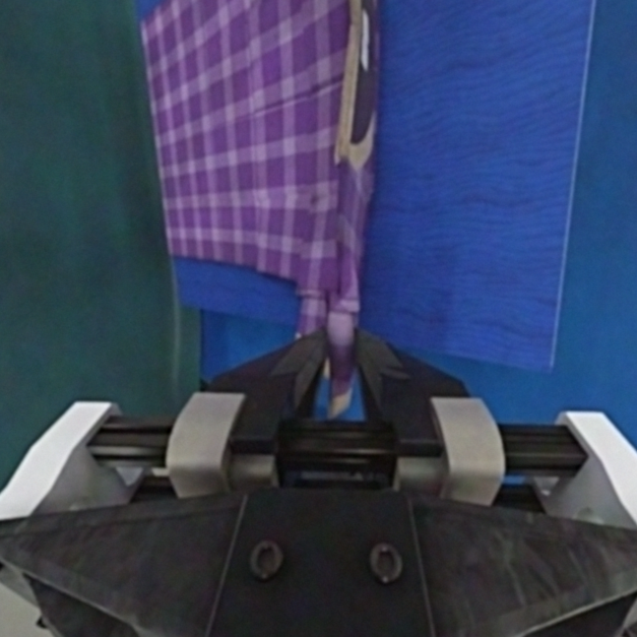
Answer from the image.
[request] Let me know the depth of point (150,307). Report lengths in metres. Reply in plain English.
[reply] Relative to the camera, point (150,307) sits at a depth of 0.624 m.
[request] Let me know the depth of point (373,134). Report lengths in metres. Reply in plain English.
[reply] Relative to the camera, point (373,134) sits at a depth of 0.207 m.
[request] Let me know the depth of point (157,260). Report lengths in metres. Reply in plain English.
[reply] Relative to the camera, point (157,260) sits at a depth of 0.612 m.
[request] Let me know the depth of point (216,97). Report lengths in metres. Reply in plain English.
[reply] Relative to the camera, point (216,97) sits at a depth of 0.325 m.
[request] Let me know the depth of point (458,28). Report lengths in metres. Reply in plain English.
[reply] Relative to the camera, point (458,28) sits at a depth of 0.169 m.
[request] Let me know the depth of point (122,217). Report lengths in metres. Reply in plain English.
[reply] Relative to the camera, point (122,217) sits at a depth of 0.560 m.
